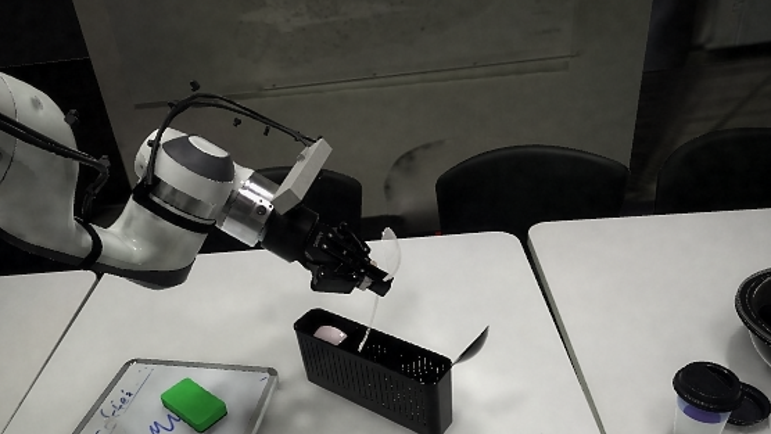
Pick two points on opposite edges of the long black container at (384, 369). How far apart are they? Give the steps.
Actual size ≈ 26.3 cm
Opposite edges: (293, 329), (451, 404)
Size in the image = sqrt((451 - 293)^2 + (404 - 329)^2) = 175 px
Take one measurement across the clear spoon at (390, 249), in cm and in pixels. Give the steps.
Actual size ≈ 6.3 cm
Opposite edges: (390, 229), (392, 278)
Size in the image = sqrt((392 - 390)^2 + (278 - 229)^2) = 49 px
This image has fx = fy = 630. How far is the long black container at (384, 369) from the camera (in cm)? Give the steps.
Distance = focal length * actual size / size in the image = 630 * 26.3 / 175 = 94.7 cm
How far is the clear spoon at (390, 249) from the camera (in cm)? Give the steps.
Distance = focal length * actual size / size in the image = 630 * 6.3 / 49 = 81.0 cm
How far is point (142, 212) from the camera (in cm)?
69.8
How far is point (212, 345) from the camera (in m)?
1.15
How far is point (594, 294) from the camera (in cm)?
116.2
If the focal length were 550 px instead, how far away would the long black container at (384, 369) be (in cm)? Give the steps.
Distance = focal length * actual size / size in the image = 550 * 26.3 / 175 = 82.7 cm
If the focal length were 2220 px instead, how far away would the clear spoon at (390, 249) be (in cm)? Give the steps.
Distance = focal length * actual size / size in the image = 2220 * 6.3 / 49 = 285.4 cm
